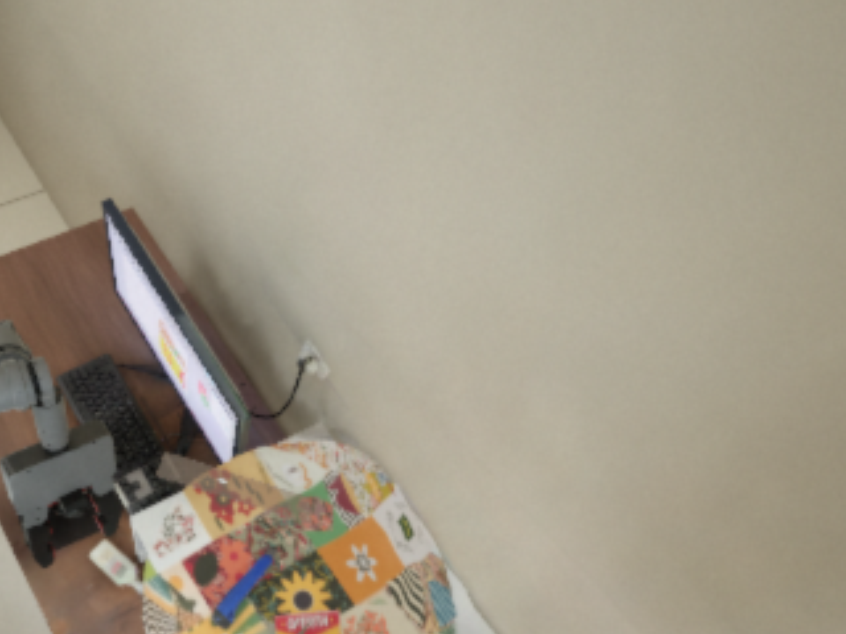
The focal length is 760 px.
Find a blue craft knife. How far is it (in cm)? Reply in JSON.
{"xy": [252, 579], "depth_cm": 131.7}
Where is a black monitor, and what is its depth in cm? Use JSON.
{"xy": [128, 270], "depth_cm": 158.8}
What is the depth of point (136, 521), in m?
1.352
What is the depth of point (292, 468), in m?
1.447
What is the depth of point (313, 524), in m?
1.397
